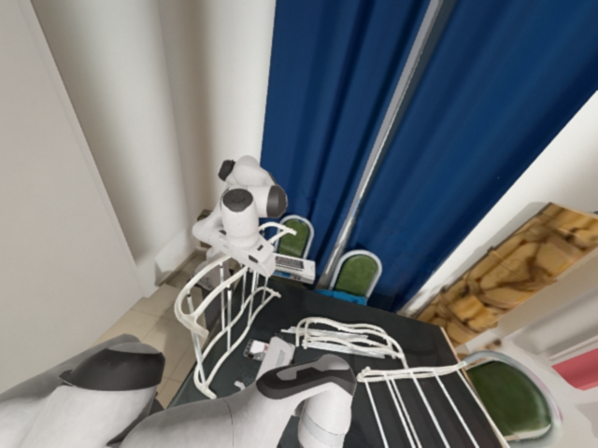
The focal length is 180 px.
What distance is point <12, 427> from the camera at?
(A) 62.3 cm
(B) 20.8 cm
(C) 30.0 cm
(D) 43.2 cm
(B) 20.8 cm
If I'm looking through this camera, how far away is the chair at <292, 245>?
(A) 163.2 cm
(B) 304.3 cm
(A) 163.2 cm
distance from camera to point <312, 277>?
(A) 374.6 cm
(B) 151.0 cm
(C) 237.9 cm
(B) 151.0 cm
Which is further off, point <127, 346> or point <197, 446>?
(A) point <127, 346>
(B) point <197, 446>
(A) point <127, 346>
